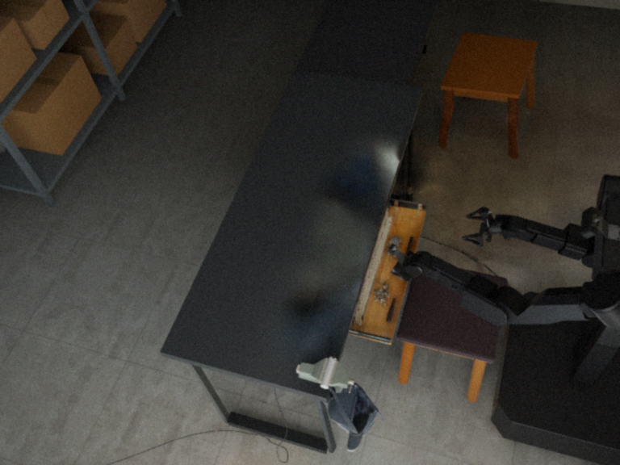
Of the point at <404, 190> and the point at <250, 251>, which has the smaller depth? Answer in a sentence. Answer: Of the point at <404, 190> and the point at <250, 251>, the lower depth value goes to the point at <250, 251>.
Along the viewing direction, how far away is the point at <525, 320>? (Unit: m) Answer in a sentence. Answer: The distance between the lens and the point at <525, 320> is 1.98 metres.
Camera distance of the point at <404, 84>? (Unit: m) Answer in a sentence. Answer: The range from the camera to the point at <404, 84> is 2.80 metres.
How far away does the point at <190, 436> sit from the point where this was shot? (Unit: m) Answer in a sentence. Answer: From where the picture was taken, the point at <190, 436> is about 2.80 metres away.
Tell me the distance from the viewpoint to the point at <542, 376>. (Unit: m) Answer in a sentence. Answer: The point at <542, 376> has a depth from the camera of 2.55 metres.
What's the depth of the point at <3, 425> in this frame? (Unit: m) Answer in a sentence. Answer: The point at <3, 425> has a depth from the camera of 2.91 metres.
